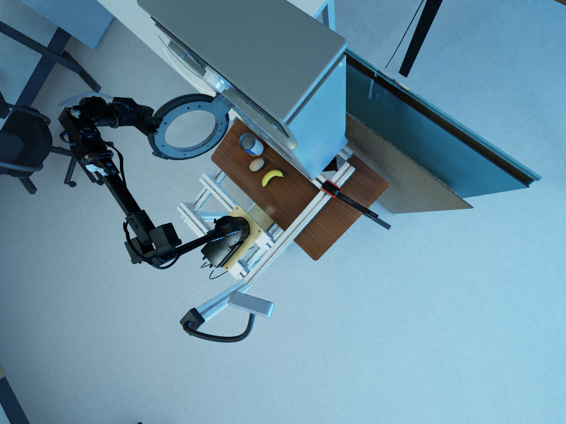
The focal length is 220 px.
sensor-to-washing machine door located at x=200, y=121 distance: 67 cm
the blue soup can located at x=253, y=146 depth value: 77 cm
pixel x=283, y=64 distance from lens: 32 cm
